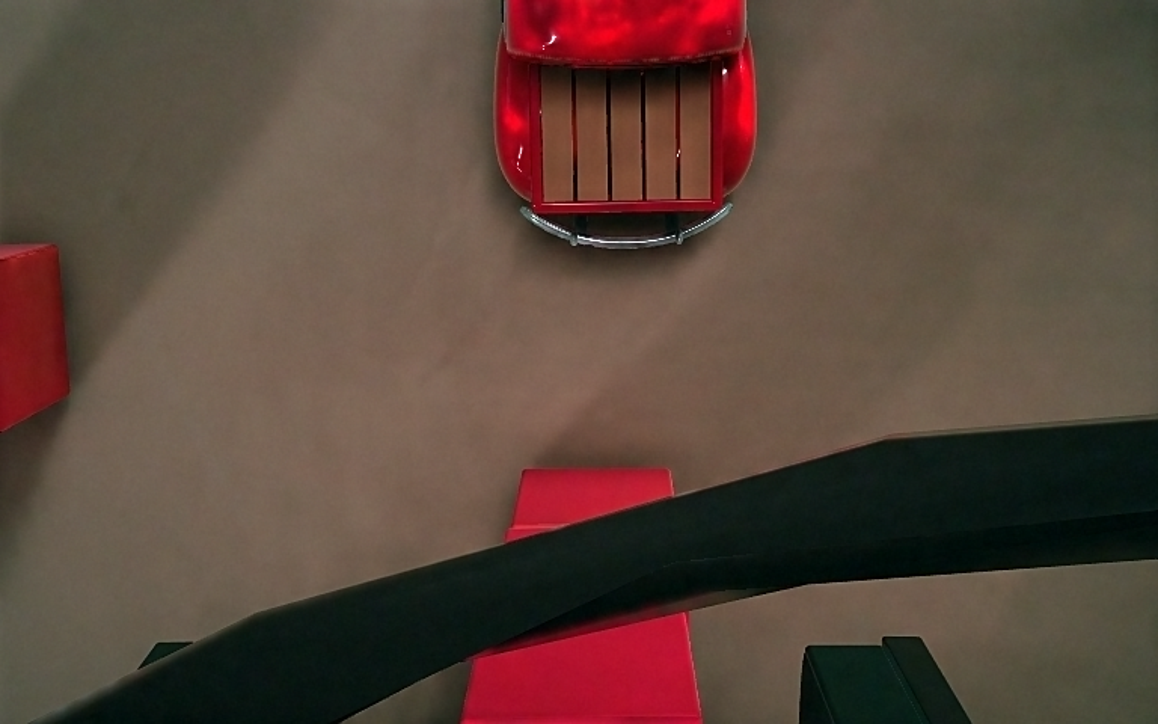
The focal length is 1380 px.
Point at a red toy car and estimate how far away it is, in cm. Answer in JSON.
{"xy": [587, 127], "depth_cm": 25.2}
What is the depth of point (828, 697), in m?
0.161
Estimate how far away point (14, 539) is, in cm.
29.5
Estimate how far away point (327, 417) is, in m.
0.289
